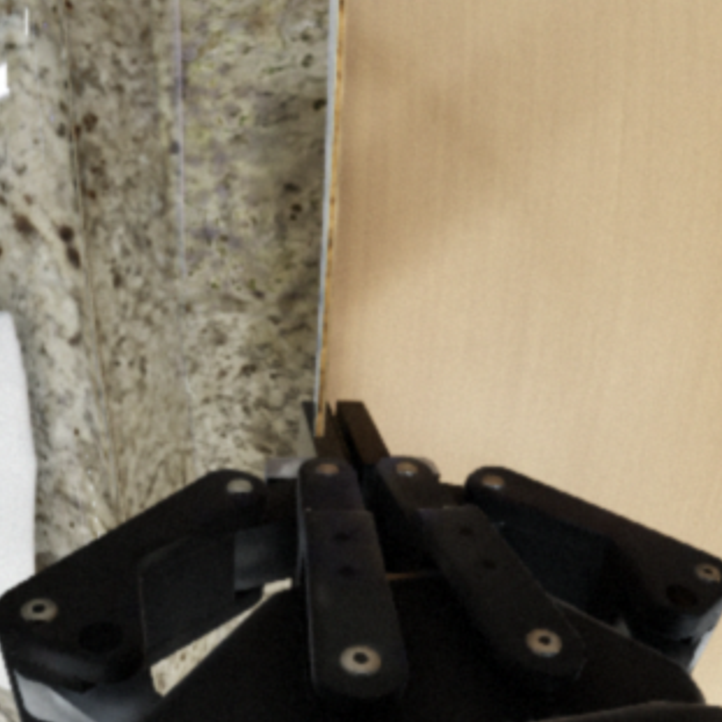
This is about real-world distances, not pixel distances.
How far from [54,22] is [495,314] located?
0.235 metres

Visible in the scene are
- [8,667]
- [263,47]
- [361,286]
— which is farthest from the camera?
[263,47]

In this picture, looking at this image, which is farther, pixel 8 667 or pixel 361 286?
pixel 361 286

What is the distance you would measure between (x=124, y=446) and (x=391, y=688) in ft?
0.970

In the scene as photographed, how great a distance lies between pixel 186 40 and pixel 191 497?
0.315 metres

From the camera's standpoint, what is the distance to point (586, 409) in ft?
0.679

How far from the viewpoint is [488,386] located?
197mm

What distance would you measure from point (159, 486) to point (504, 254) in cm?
26.5

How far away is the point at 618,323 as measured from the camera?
0.655ft

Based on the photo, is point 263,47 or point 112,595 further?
point 263,47

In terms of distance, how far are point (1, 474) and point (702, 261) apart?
0.300 meters

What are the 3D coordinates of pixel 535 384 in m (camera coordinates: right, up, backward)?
(0.055, -0.007, -0.200)

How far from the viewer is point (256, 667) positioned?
0.256 feet

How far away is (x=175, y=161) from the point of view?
0.358 m

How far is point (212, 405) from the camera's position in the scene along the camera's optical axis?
1.282 ft

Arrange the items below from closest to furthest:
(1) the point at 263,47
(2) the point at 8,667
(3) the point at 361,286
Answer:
(2) the point at 8,667 < (3) the point at 361,286 < (1) the point at 263,47

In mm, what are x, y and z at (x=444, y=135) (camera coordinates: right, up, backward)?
(24, 62, -171)

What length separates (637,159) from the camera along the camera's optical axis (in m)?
0.184

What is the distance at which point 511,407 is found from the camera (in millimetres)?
201

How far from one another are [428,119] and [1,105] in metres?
0.203

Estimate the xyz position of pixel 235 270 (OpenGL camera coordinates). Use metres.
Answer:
(-0.071, 0.052, -0.364)

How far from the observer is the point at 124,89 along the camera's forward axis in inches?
12.62

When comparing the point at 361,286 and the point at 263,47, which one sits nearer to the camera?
the point at 361,286
